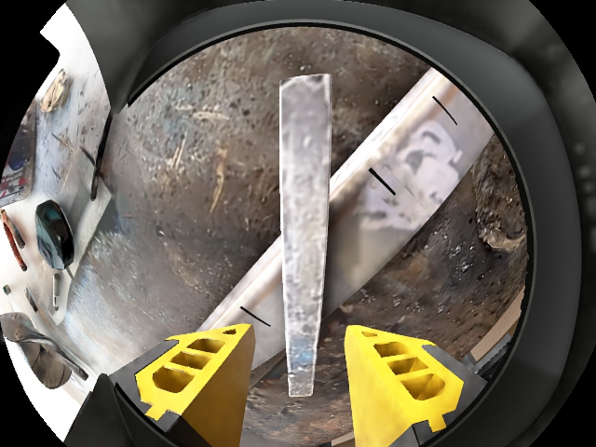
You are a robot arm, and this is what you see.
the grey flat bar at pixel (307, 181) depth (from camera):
9.1 centimetres
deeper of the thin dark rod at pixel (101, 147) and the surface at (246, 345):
The thin dark rod at pixel (101, 147)
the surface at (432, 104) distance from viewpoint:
8.4 centimetres
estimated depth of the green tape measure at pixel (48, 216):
13.3 centimetres
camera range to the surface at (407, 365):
5.4 centimetres
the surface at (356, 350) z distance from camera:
7.1 centimetres
